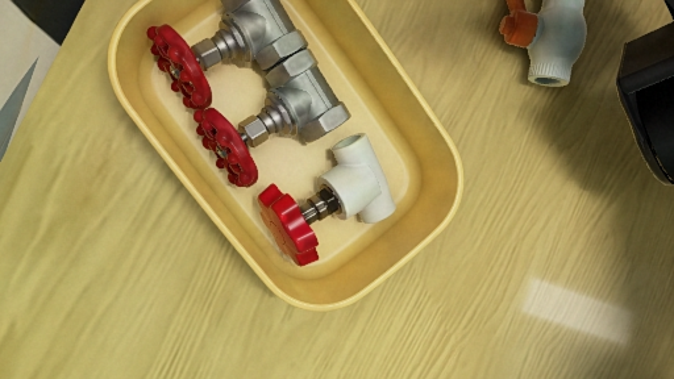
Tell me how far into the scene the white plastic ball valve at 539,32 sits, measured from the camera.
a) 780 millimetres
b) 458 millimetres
b
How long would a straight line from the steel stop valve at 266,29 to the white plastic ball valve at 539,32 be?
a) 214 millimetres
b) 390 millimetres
a
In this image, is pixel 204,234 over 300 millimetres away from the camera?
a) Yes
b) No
a
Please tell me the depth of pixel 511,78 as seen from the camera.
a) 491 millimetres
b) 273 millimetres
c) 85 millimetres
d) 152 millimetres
a
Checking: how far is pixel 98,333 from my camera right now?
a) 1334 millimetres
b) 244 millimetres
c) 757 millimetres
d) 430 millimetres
d
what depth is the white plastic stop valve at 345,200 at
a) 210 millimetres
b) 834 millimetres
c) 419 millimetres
c
